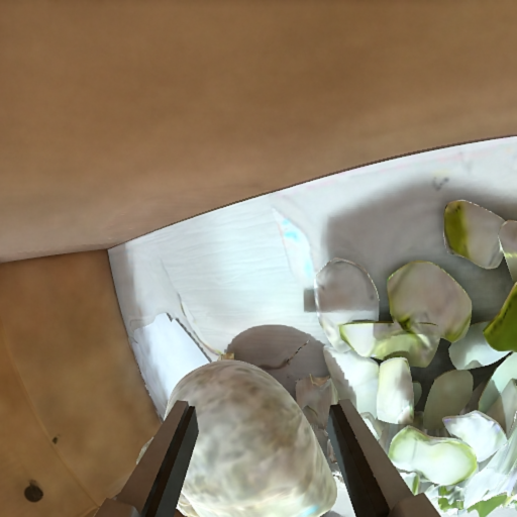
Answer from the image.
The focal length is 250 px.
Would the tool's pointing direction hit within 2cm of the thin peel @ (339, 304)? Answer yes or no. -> no
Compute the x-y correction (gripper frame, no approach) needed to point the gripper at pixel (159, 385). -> Go 11.9cm left and 10.9cm down.
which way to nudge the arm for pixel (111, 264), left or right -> Pretty sure it's left.
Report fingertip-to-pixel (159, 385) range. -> Around 24.1cm, I'd say.
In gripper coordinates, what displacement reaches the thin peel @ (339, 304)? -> Go 4.4cm right, 2.4cm up and 6.5cm forward.
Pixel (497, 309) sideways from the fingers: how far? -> Around 12.7cm right.
